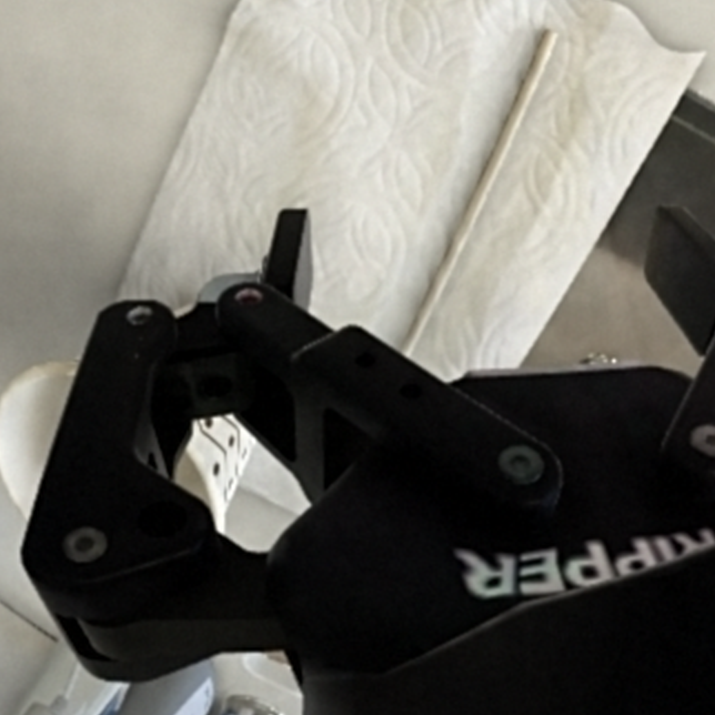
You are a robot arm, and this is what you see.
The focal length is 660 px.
- Euclidean the surface at (580,189)–the paper towel @ (387,43): 3.8 inches
- the surface at (527,420)-the paper towel @ (387,43) closer to camera: the surface at (527,420)
- estimated depth of the surface at (76,52): 10.5 inches
- the surface at (580,189) depth (from camera): 9.7 inches
- camera range to the surface at (534,109): 9.5 inches
